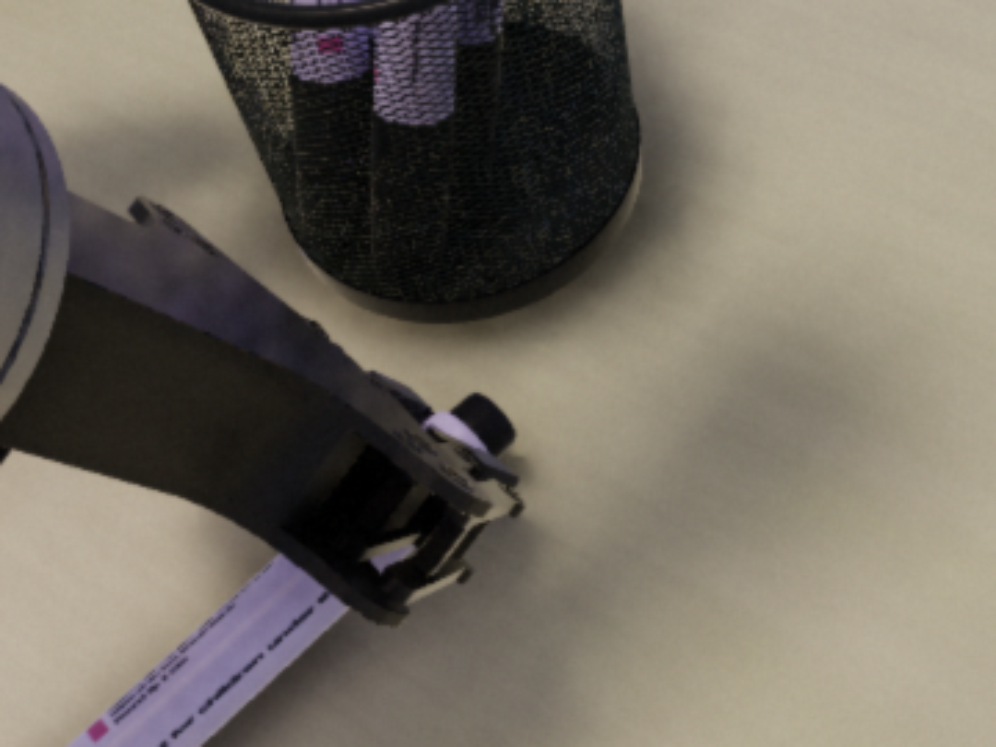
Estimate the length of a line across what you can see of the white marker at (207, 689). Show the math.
Actual size ≈ 1.7 cm
Endpoints: (171, 650), (232, 716)
Size in the image = √((232 - 171)² + (716 - 650)²) = 90 px
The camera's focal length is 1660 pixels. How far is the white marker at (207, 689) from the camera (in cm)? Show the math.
Depth = focal length × actual size / size in the image = 1660 × 1.7 / 90 = 31.4 cm
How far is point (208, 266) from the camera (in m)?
0.277
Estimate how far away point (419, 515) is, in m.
0.298
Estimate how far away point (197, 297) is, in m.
0.244
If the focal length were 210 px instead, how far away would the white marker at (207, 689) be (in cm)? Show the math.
Depth = focal length × actual size / size in the image = 210 × 1.7 / 90 = 4.0 cm
